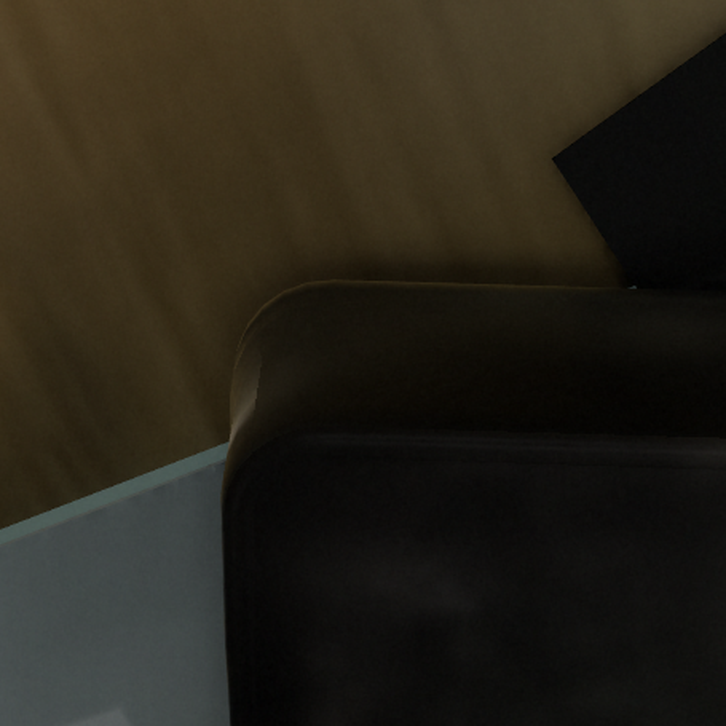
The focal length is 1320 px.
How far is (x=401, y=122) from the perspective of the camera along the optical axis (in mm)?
119

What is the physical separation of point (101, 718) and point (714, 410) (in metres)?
0.078

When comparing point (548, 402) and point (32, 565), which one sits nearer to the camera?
point (548, 402)

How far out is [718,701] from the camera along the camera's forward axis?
10.5 cm

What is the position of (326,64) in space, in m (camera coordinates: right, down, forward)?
(-0.003, -0.026, 0.117)

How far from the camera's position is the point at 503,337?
109 millimetres

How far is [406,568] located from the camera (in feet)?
0.326

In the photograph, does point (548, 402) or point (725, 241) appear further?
point (725, 241)

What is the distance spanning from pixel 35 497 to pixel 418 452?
0.055 m

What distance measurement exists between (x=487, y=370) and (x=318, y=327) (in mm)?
15

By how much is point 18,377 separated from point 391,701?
0.051 m

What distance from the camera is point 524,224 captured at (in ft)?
0.405

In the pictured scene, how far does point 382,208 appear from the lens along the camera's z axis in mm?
123

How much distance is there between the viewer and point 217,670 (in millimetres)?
139

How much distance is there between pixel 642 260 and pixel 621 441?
0.032m

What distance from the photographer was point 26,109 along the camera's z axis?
118mm

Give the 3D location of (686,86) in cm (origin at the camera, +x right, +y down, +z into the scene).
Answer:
(2.8, -2.4, 11.7)

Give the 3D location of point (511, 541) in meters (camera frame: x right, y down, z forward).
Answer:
(0.011, 0.013, 0.098)

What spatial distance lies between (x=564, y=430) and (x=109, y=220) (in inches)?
1.97

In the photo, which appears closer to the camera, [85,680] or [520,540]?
[520,540]

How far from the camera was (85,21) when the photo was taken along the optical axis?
4.53 inches
